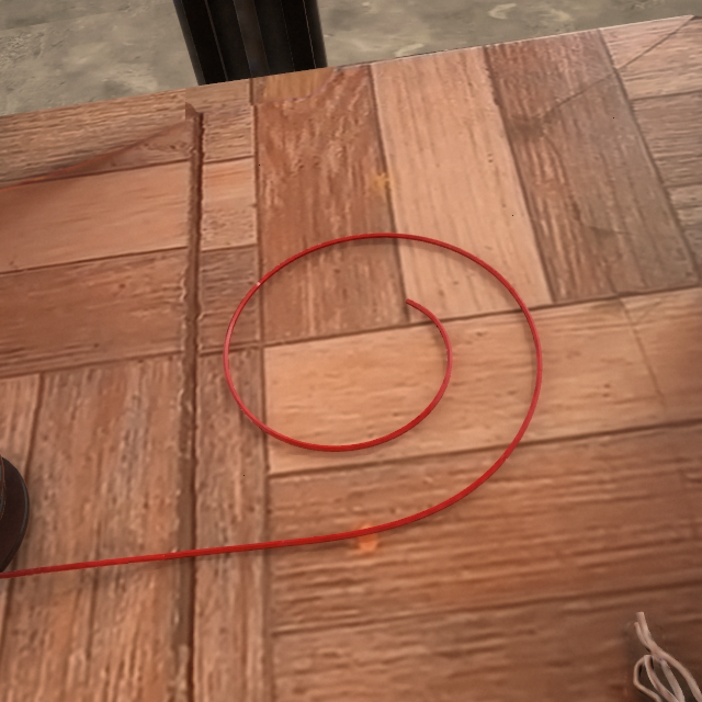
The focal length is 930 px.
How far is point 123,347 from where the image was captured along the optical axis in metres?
0.326

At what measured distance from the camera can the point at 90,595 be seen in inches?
10.69

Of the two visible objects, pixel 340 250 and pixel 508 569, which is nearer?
pixel 508 569

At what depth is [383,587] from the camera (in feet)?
0.861

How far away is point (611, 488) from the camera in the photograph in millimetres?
272

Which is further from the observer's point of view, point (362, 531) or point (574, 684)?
point (362, 531)

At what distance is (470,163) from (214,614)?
196 mm

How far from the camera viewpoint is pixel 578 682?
0.241 m

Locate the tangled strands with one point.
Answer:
[656,656]

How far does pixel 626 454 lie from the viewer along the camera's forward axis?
0.278m

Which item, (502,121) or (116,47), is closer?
(502,121)

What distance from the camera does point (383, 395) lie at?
0.989 feet

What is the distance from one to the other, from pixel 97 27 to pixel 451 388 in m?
2.101

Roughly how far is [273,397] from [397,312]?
0.173 ft

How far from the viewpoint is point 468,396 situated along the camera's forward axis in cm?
29.7

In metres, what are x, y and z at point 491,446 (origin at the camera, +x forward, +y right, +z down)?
(0.285, 0.043, 0.029)

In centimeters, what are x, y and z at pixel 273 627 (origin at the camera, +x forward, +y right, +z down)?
(25.9, -2.2, 7.7)

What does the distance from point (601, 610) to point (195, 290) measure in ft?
0.582
